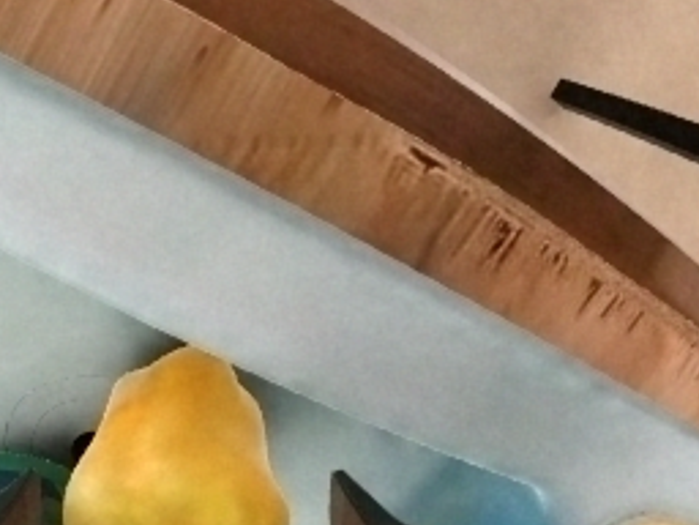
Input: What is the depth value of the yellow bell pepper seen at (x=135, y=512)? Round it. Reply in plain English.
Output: The yellow bell pepper seen at (x=135, y=512) is at a depth of 0.12 meters.
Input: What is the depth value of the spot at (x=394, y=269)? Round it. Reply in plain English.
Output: The spot at (x=394, y=269) is at a depth of 0.12 meters.
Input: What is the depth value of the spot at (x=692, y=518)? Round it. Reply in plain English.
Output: The spot at (x=692, y=518) is at a depth of 0.17 meters.
